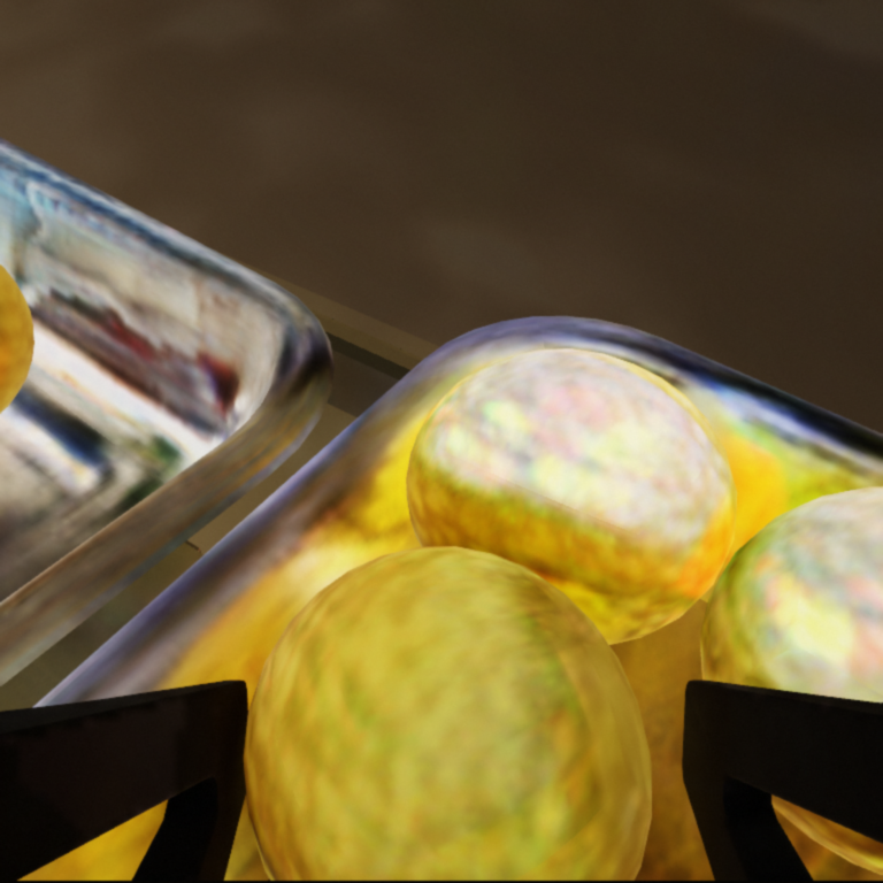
For the fingertips to be even with the surface at column 565, row 478, the arm must advance 1.4 cm.
For the fingertips to be even with the surface at column 692, row 528, the arm must advance 1.6 cm.
For the fingertips to be even with the surface at column 844, row 445, the arm must advance 4.1 cm.
The lateral move that lines the hand up with the surface at column 692, row 528 is 3.5 cm to the right.
To reach the surface at column 565, row 478, the hand has to go right.
Aligning the claw with the surface at column 844, row 445 in the gripper frame takes 7.0 cm to the right and 3.3 cm up.
